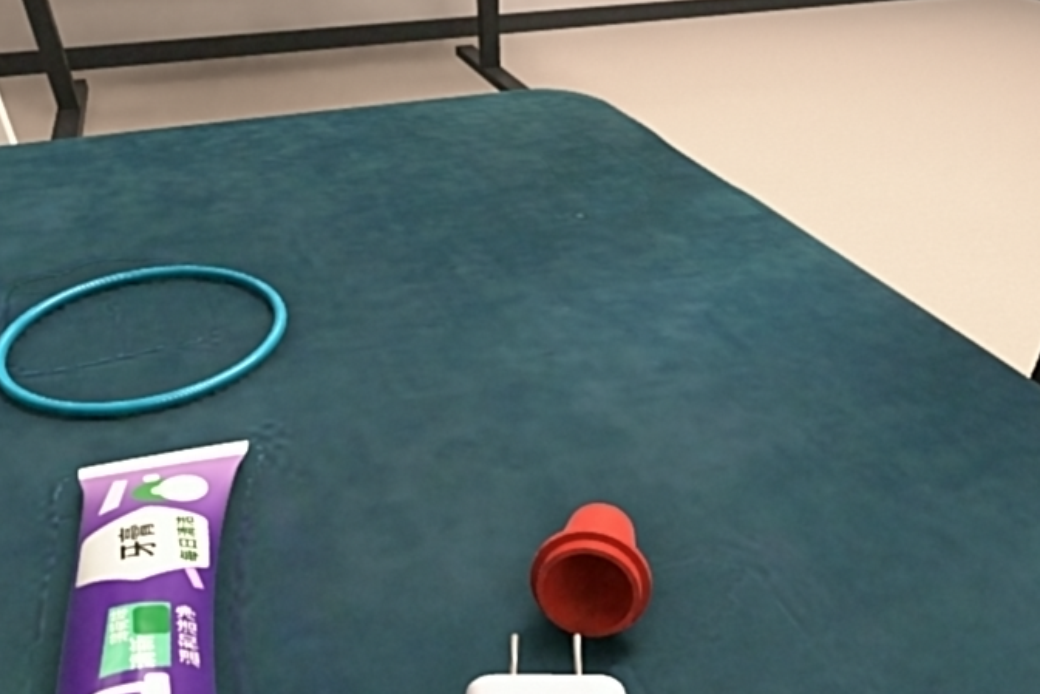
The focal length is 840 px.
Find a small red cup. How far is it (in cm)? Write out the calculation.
Location: (591, 585)
Edge pixels: (556, 534), (638, 619)
Span in the image = sqrt((638 - 556)**2 + (619 - 534)**2) = 118 px
Actual span ~ 3.4 cm
Distance = focal length * actual span / span in the image = 840 * 3.4 / 118 = 24.2 cm
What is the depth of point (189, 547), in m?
0.239
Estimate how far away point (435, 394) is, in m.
0.333
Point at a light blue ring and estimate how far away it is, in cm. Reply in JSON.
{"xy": [161, 402], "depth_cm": 32.2}
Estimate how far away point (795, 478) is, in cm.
29.5
